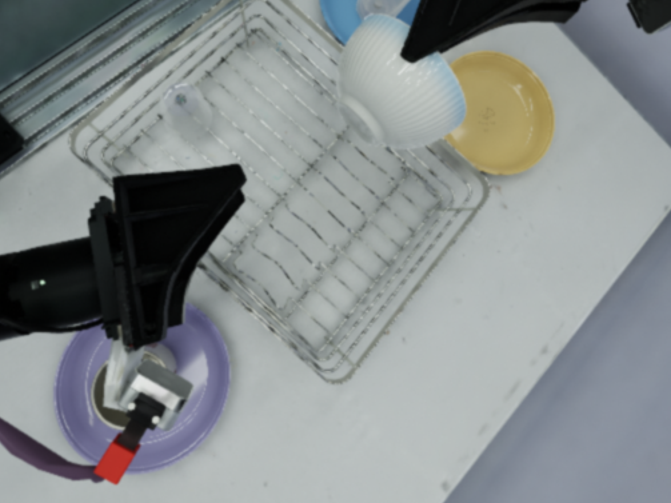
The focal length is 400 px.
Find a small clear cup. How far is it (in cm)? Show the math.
Pixel: (179, 104)
Edges: (169, 81), (197, 137)
Apparent size = √((197 - 169)² + (137 - 81)²) = 63 px
Physical size ≈ 8.0 cm
Depth = focal length × physical size / apparent size = 400 × 8.0 / 63 = 50.8 cm
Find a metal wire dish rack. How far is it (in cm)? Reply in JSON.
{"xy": [202, 22], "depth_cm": 47.5}
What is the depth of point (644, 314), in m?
0.571
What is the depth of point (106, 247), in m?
0.254
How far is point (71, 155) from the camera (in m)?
0.528
